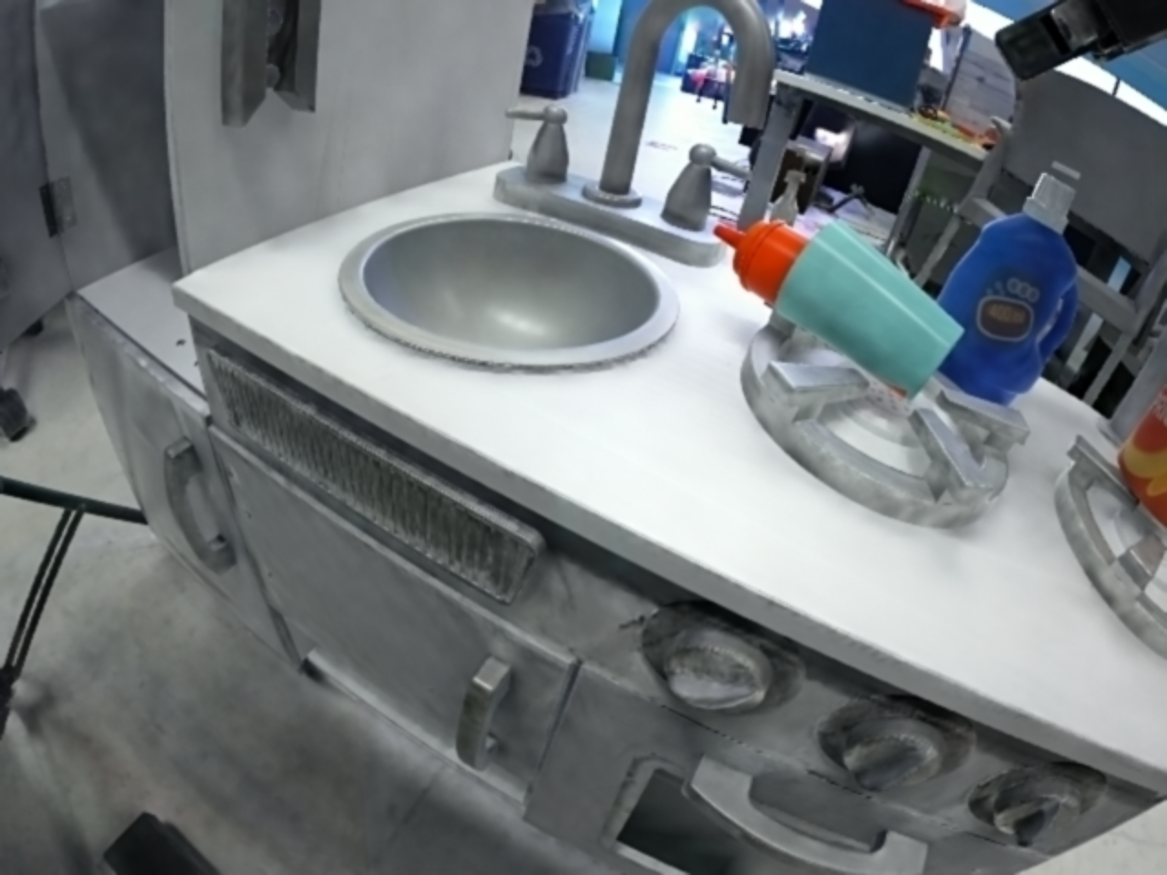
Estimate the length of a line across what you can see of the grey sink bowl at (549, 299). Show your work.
Physical size ≈ 15.9 cm
Edge pixels: (339, 274), (680, 308)
Size in pixels = √((680 - 339)² + (308 - 274)²) = 343 px
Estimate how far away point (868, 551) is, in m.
0.177
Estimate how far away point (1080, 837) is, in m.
0.152
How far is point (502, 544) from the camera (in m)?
0.202
